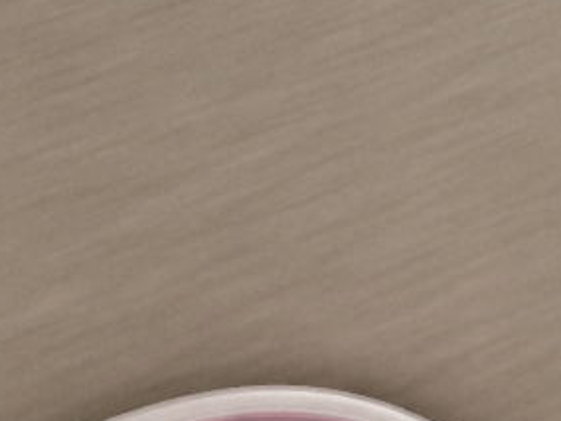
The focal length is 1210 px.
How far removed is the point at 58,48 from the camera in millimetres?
236

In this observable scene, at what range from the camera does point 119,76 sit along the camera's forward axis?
9.29 inches

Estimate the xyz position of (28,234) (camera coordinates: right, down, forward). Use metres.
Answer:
(-0.047, 0.004, 0.226)

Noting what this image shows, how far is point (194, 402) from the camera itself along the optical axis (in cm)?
20.0

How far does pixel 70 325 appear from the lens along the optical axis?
8.73 inches

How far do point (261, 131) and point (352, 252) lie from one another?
2.9cm

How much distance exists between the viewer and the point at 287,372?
223 mm

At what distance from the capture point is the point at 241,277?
22.7 centimetres

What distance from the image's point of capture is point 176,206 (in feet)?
0.754

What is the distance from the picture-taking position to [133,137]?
9.17 inches

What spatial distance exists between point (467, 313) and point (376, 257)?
0.065ft

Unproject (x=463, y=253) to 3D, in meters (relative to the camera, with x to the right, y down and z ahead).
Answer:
(0.035, 0.008, 0.233)

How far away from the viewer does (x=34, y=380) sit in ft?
0.717

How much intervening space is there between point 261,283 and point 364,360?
2.4cm

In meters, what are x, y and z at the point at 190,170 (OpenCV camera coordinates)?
(-0.017, -0.008, 0.232)

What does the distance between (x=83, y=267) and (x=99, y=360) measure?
18mm

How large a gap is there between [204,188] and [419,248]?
43mm
